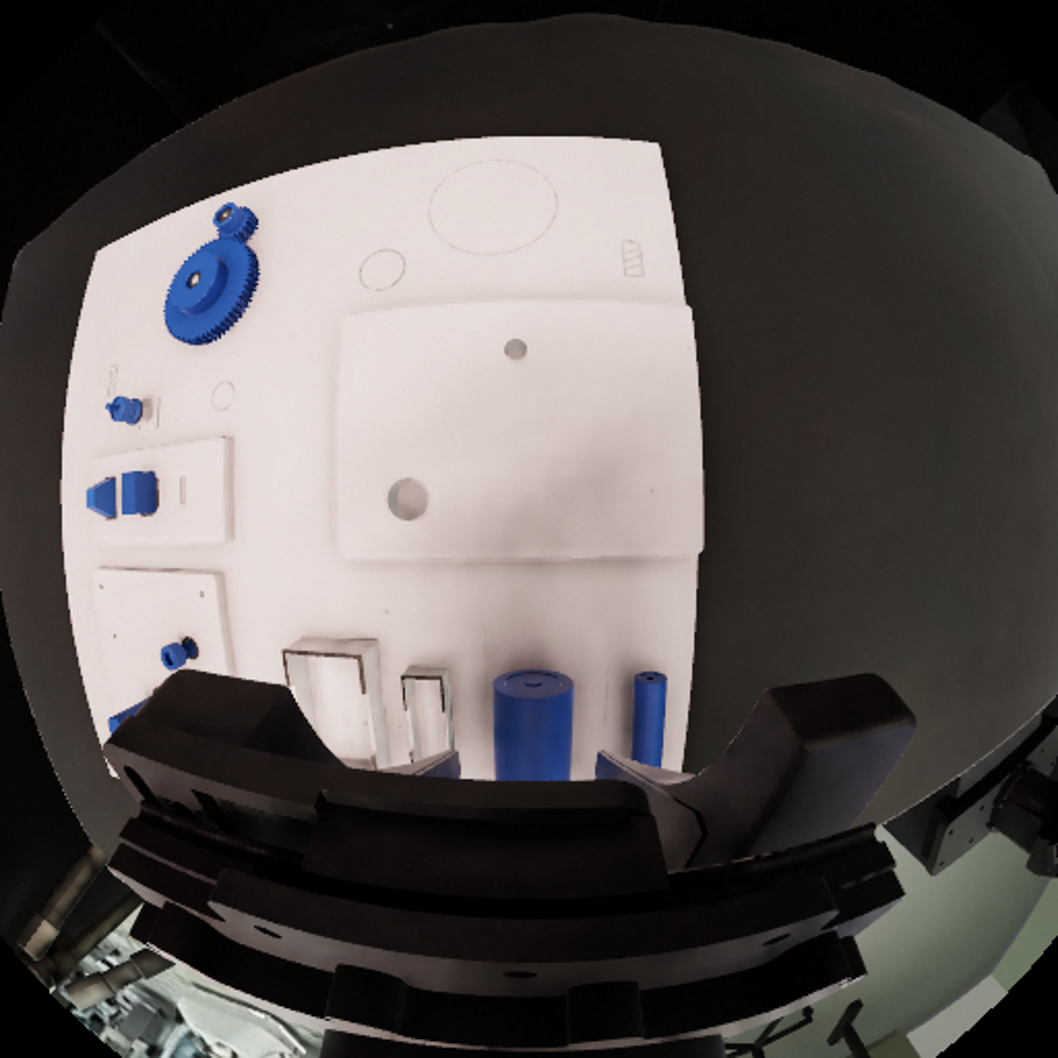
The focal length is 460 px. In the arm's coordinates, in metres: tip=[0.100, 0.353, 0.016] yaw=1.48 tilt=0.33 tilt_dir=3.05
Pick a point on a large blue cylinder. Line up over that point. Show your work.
Large blue cylinder: at (544, 713)
Going straight down, the gripper lands at: (528, 737)
Offset right in the picture ≈ 0.006 m
Offset up in the picture ≈ 0.010 m
Picture right, in the arm's axes = (cos(yaw), sin(yaw)) = (cos(1.48), sin(1.48)) = (0.091, 0.996)
Picture up, in the arm's axes = (-sin(yaw), cos(yaw)) = (-0.996, 0.091)
Move = offset right · picture right + offset up · picture up = 0.006 · (0.091, 0.996) + 0.010 · (-0.996, 0.091) = (-0.009, 0.007) m
New position = tip + move = (0.100, 0.353) + (-0.009, 0.007) = (0.091, 0.360) m
Distance to move = √((-0.009)² + 0.007²) = 0.011 m
Lined up before the move (within 0.02 m)? 0.011 < 0.02, so yes
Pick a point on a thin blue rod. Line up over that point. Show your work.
Thin blue rod: at (647, 730)
Going straight down, the gripper lands at: (528, 737)
Offset right in the picture ≈ 0.052 m
Offset up in the picture ≈ -0.008 m
Picture right, in the arm's axes = (cos(yaw), sin(yaw)) = (cos(1.48), sin(1.48)) = (0.091, 0.996)
Picture up, in the arm's axes = (-sin(yaw), cos(yaw)) = (-0.996, 0.091)
Move = offset right · picture right + offset up · picture up = 0.052 · (0.091, 0.996) + (-0.008) · (-0.996, 0.091) = (0.013, 0.051) m
New position = tip + move = (0.100, 0.353) + (0.013, 0.051) = (0.113, 0.404) m
Distance to move = √(0.013² + 0.051²) = 0.053 m
Lined up before the move (within 0.02 m)? 0.053 ≥ 0.02, so no
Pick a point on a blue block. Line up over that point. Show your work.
Blue block: at (145, 494)
Going straight down, the gripper lands at: (528, 737)
Offset right in the picture ≈ -0.192 m
Offset up in the picture ≈ 0.095 m
Picture right, in the arm's axes = (cos(yaw), sin(yaw)) = (cos(1.48), sin(1.48)) = (0.091, 0.996)
Picture up, in the arm's axes = (-sin(yaw), cos(yaw)) = (-0.996, 0.091)
Move = offset right · picture right + offset up · picture up = -0.192 · (0.091, 0.996) + 0.095 · (-0.996, 0.091) = (-0.112, -0.183) m
New position = tip + move = (0.100, 0.353) + (-0.112, -0.183) = (-0.012, 0.170) m
Distance to move = √((-0.112)² + (-0.183)²) = 0.215 m
Lined up before the move (within 0.02 m)? 0.215 ≥ 0.02, so no
